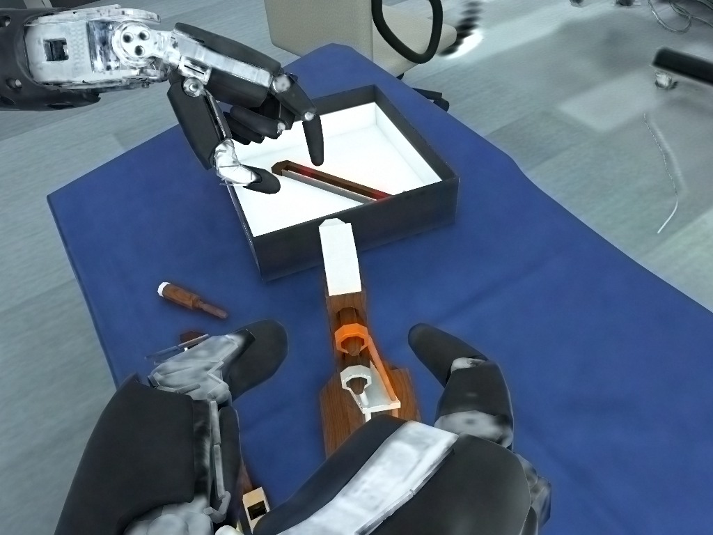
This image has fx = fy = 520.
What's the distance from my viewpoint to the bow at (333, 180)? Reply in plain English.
729 millimetres, roughly.
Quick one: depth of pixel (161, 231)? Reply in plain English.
It's roughly 696 millimetres from the lens.
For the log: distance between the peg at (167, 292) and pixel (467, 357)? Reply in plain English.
Around 507 millimetres, point to point.
